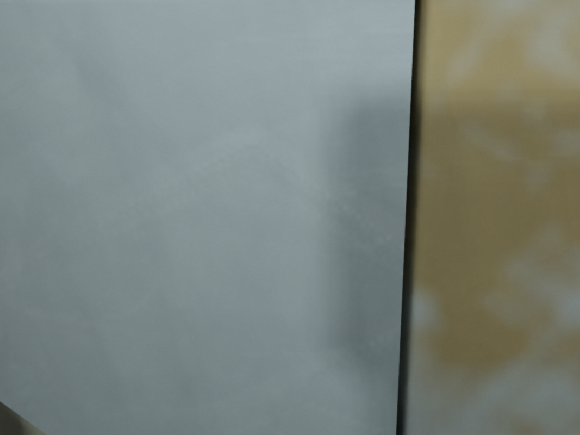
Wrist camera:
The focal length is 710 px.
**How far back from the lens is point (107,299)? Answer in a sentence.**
I'd say 3 inches.

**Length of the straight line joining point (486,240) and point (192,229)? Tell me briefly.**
About 1 inch.

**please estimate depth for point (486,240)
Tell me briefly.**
Roughly 3 inches.

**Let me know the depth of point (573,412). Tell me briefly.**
Estimated at 3 inches.

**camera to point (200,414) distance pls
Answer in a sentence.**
I'd estimate 3 inches.

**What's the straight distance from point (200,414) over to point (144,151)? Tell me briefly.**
Best guess: 1 inch.

